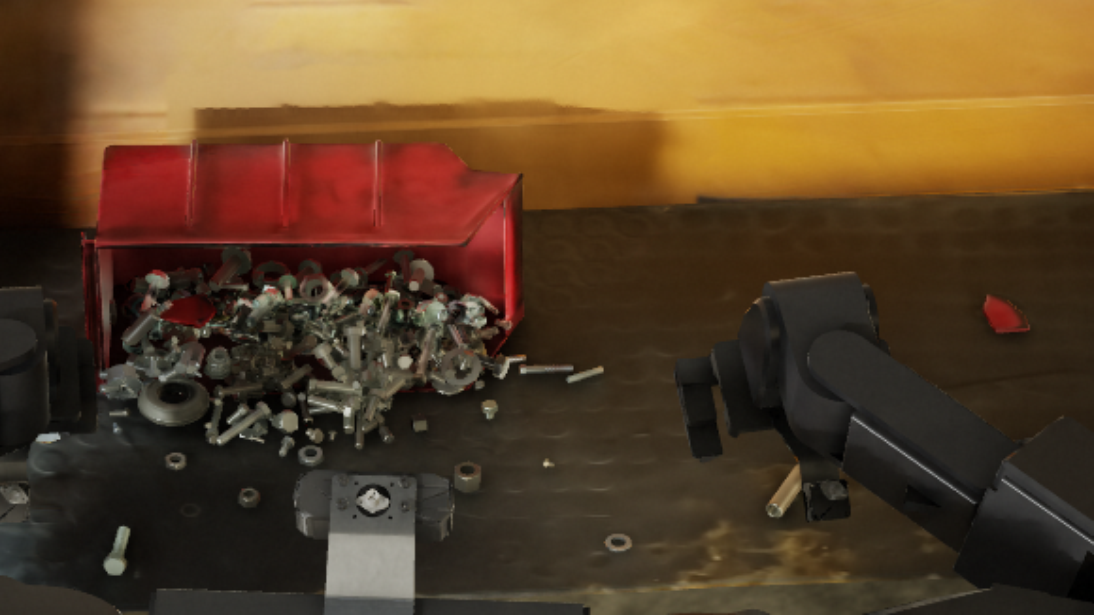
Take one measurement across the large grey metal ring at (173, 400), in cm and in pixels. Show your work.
Physical span ≈ 5.0 cm
Edges: (138, 400), (209, 400)
Apparent span = 209 − 138 = 71 px
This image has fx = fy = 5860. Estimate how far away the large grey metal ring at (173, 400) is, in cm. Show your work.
Depth = focal length × physical span ÷ apparent span = 5860 × 5.0 ÷ 71 = 412.7 cm
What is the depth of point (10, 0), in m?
4.148
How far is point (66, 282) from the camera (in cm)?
421.3
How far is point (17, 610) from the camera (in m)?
3.469
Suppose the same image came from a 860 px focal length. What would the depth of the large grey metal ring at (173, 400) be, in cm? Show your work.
Depth = focal length × physical span ÷ apparent span = 860 × 5.0 ÷ 71 = 60.6 cm
